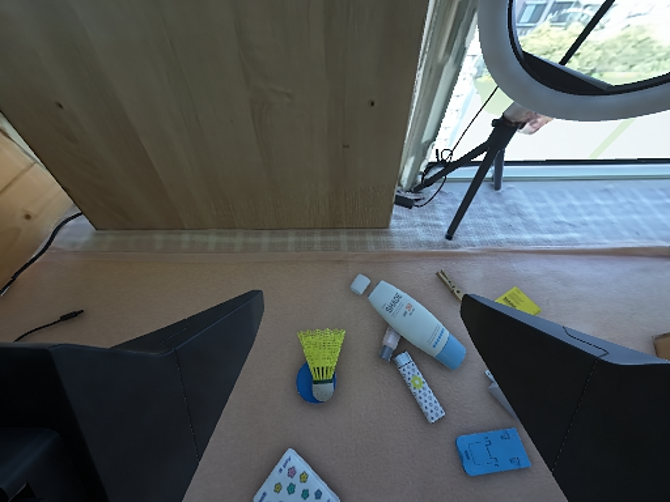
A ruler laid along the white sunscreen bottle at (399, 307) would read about 4.7 inches.
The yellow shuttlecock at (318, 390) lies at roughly 11.9 inches from the camera.
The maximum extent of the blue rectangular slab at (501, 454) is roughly 3.1 inches.
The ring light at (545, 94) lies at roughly 12.1 inches from the camera.
